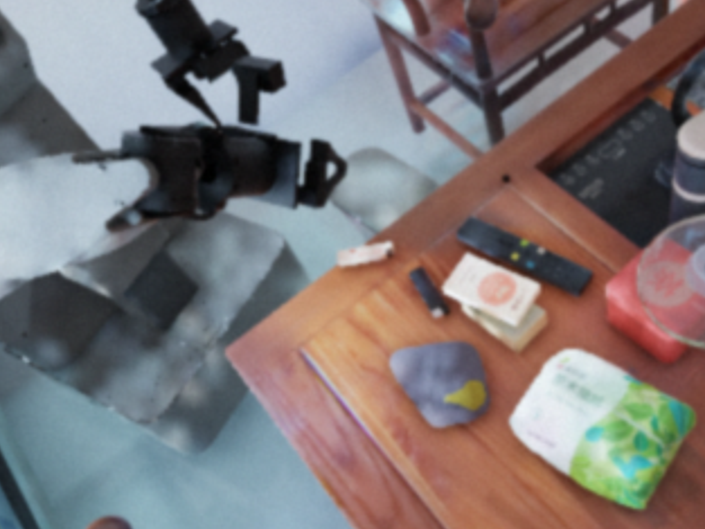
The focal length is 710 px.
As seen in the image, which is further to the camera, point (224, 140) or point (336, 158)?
point (336, 158)

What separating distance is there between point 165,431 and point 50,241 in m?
0.932

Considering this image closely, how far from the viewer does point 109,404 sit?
4.971 ft

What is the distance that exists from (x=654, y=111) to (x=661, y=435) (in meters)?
0.522

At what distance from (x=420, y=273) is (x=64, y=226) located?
397 millimetres

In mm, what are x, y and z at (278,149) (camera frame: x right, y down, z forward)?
(-67, -110, 735)

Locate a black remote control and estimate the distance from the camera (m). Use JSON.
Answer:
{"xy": [570, 275], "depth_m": 0.798}

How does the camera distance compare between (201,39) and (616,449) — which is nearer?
(616,449)

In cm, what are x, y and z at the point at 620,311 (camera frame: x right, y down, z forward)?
(28.7, 5.0, 72.2)

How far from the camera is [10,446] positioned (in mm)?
1658

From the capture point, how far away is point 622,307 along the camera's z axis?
2.324ft

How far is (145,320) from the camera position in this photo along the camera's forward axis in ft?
5.250

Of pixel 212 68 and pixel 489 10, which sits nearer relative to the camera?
pixel 212 68

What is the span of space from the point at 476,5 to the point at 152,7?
58.4 centimetres

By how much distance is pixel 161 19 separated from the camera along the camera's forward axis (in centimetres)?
88.3

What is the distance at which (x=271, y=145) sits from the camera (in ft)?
2.422

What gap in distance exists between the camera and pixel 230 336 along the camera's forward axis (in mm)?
1552

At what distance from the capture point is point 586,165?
3.069ft
